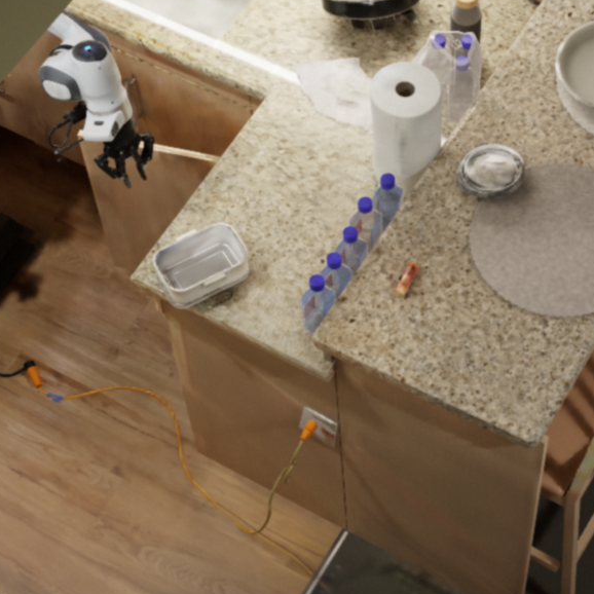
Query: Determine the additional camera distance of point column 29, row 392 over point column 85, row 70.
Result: approximately 110cm
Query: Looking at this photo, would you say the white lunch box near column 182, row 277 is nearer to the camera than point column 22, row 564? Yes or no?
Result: yes
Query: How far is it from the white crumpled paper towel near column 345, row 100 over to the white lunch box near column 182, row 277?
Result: approximately 60cm
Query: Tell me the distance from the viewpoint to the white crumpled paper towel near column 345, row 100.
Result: approximately 383cm
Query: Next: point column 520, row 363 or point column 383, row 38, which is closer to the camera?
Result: point column 520, row 363
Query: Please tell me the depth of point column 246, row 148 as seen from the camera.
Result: approximately 377cm
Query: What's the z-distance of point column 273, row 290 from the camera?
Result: approximately 357cm
